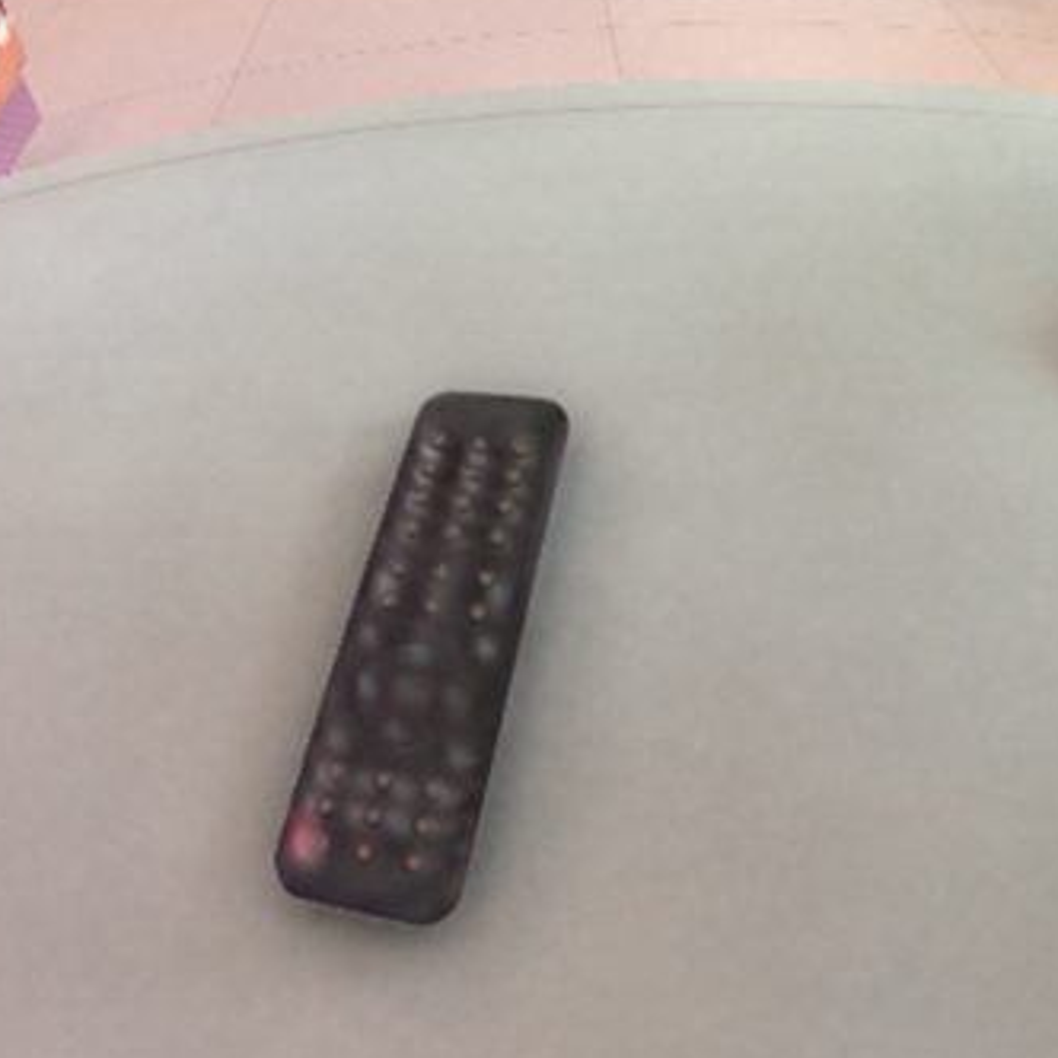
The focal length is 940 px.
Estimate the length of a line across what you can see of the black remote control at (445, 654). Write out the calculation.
Real size ≈ 4.6 cm
Endpoints: (344, 629), (516, 672)
Size in the image = √((516 − 344)² + (672 − 629)²) = 177 px
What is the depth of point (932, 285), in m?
0.31
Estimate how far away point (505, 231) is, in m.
0.35
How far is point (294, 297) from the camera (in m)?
0.34
